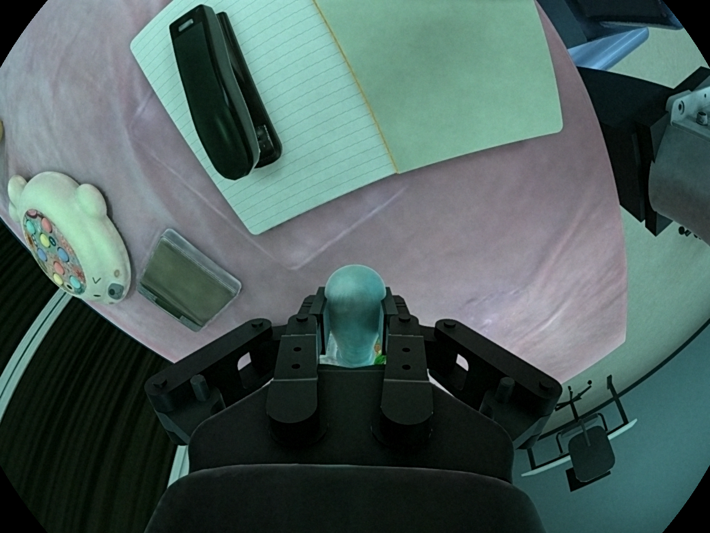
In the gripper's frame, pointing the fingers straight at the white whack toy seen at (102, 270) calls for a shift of 31.1 cm left and 1.1 cm down.
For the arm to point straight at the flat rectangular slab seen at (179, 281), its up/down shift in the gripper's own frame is 3.2 cm down.
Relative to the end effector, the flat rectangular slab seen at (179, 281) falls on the left.
